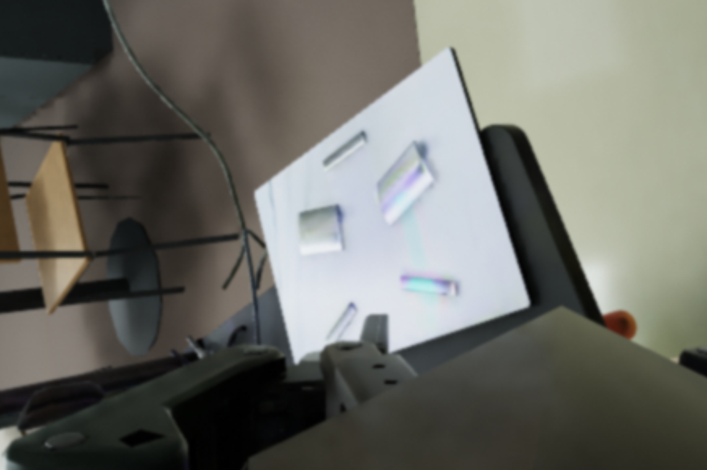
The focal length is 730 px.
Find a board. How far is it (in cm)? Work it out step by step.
Pixel: (351, 221)
Endpoints: (348, 121), (418, 343)
Size in pixels = √((418 - 348)² + (343 - 121)²) = 233 px
Actual size ≈ 19.3 cm
Distance = focal length · actual size / size in pixels = 730 · 19.3 / 233 = 60.5 cm
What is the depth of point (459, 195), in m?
0.527
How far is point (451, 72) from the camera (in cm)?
52.6
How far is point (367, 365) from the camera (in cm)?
12.3
